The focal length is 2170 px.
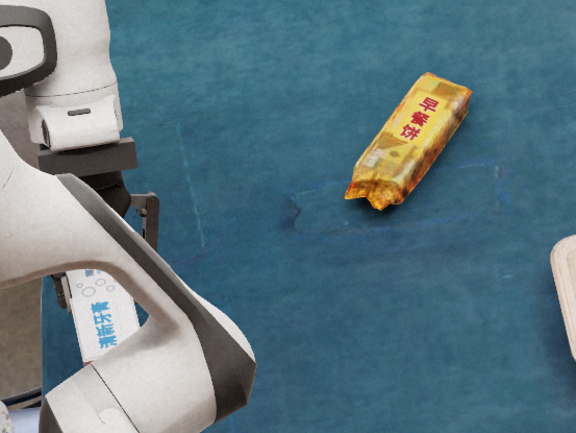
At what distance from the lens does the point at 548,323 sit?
221.1 cm

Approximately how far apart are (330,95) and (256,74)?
96mm

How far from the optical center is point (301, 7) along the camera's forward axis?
2602 millimetres

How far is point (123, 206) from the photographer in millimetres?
2074

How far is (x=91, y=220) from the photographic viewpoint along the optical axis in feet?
5.321

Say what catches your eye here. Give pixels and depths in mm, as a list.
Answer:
- yellow biscuit pack [449, 100]: 2401 mm

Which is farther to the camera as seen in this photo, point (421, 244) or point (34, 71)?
point (421, 244)

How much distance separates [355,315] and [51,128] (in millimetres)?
429

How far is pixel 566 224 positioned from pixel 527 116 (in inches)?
6.94

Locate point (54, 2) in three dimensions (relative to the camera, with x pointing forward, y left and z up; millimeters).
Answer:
(1992, 214, 196)

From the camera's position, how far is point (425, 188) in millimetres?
2366

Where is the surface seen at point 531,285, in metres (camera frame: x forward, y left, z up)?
(2.251, -0.253, -0.071)

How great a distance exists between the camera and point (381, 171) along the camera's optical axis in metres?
2.330

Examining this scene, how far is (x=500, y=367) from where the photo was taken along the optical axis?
85.61 inches

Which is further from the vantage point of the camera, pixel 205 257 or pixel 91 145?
pixel 205 257

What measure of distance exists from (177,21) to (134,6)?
6.3cm

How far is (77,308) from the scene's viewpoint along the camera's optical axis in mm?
2072
